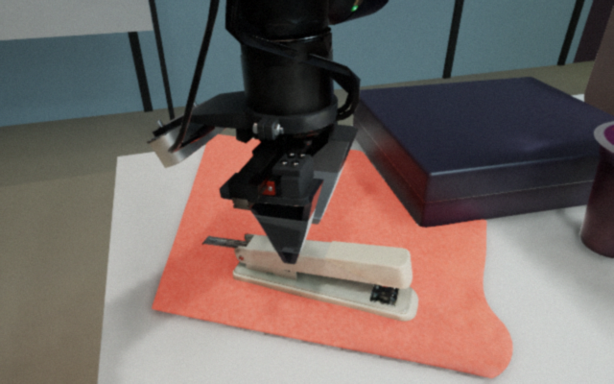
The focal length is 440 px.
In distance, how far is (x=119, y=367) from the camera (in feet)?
1.07

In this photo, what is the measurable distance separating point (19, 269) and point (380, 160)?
1.48 meters

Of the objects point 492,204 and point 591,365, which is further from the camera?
point 492,204

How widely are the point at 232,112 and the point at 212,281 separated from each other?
0.578ft

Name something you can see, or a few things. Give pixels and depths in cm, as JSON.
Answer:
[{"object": "dark navy box", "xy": [477, 156], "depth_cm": 45.6}, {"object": "beige stapler", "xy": [342, 262], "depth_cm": 35.3}]

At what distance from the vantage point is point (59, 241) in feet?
5.39

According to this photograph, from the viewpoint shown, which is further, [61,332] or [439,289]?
[61,332]

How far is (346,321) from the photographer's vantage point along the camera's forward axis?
35.5 centimetres

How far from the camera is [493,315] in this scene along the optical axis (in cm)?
36.1

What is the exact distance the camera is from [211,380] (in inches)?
12.50

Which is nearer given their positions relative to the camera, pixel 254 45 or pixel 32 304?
pixel 254 45

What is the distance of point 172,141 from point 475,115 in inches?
15.62

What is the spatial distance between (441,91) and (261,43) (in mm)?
442

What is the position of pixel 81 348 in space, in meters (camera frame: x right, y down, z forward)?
(-0.635, 0.441, 1.237)

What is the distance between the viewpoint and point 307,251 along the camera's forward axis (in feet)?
1.21

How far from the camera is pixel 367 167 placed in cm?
57.0

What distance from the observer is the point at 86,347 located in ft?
4.08

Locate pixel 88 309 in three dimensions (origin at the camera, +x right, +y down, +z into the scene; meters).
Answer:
(-0.675, 0.363, 1.360)
